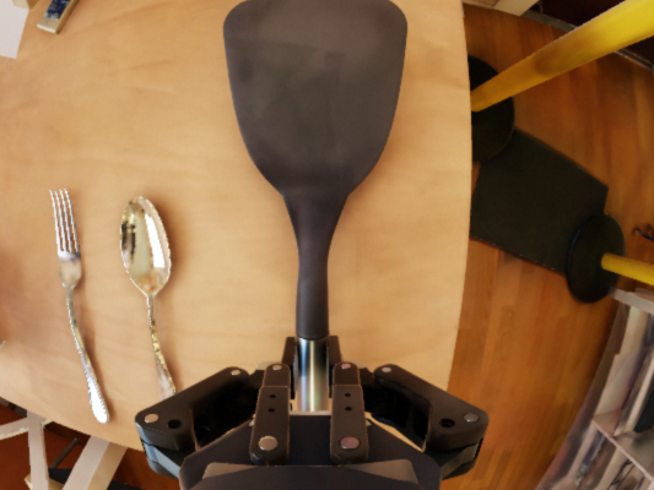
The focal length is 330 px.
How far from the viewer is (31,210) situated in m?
0.202

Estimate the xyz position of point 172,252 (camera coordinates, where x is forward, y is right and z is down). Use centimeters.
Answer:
(21.0, -10.5, 0.6)

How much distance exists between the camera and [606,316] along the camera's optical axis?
1.036m

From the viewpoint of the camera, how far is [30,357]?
0.223 m

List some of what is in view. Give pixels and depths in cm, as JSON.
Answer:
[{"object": "spoon", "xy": [142, 271], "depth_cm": 20.8}, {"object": "silver fork", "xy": [71, 272], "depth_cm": 20.7}, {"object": "black spatula", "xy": [330, 103], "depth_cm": 15.9}]

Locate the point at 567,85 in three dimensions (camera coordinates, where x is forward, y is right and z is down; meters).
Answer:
(0.892, 0.886, -0.570)

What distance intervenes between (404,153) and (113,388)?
0.298m

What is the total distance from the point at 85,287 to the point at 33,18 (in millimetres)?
267

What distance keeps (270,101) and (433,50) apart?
0.123 metres

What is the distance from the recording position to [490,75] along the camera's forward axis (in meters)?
0.855

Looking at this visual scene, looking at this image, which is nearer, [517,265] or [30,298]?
[30,298]

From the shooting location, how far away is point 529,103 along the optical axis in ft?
2.964

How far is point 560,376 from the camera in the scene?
42.05 inches

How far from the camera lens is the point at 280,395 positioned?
117 millimetres

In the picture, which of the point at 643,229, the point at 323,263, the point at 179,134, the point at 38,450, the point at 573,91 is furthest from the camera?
the point at 643,229

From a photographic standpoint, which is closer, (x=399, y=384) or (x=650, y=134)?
(x=399, y=384)

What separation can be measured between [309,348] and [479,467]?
4.894ft

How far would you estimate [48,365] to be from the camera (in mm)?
224
